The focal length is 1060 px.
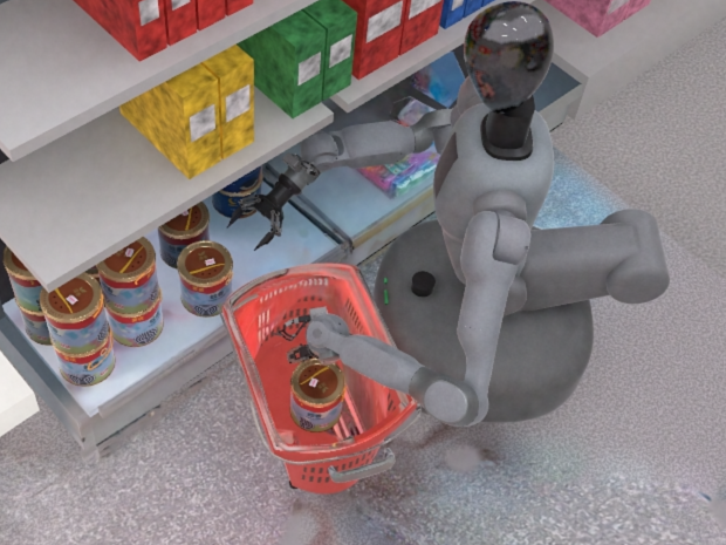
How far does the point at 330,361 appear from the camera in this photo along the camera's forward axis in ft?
7.791

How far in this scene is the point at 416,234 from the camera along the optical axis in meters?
2.819

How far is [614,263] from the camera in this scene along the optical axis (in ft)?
8.318

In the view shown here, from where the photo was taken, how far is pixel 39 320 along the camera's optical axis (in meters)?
2.520

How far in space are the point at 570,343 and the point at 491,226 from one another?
2.052 ft

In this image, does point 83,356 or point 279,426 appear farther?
point 279,426

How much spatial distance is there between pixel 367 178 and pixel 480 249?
896mm

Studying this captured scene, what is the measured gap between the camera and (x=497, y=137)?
2.206m

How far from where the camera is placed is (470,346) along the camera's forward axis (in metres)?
2.176

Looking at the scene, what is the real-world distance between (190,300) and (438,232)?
0.677 meters

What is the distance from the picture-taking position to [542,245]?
2566 mm

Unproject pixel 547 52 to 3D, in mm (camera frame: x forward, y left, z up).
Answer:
(2019, -350, 418)

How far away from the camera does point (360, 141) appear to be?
2691 mm

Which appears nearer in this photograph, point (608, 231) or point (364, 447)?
point (364, 447)

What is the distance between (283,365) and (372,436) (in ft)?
1.614

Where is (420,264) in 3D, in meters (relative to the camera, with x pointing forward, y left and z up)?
(2.756, -0.150, 0.021)

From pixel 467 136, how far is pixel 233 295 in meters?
0.715

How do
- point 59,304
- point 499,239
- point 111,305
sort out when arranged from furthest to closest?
point 111,305, point 59,304, point 499,239

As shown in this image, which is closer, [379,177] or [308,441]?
[308,441]

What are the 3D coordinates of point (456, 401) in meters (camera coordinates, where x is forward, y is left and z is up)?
(2.148, -0.188, -0.260)

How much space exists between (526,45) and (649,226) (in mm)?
777

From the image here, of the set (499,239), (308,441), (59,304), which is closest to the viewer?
(499,239)

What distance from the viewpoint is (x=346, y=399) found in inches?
108.86
